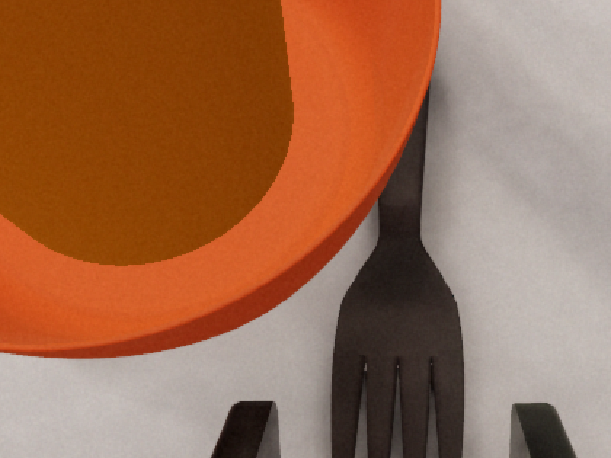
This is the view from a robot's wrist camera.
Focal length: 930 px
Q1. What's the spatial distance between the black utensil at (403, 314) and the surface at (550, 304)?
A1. 30mm.

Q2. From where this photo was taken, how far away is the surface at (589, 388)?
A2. 175mm.

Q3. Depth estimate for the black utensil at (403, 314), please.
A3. 183mm.

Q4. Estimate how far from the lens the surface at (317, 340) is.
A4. 185mm.

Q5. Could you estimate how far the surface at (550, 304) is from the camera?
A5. 182mm.

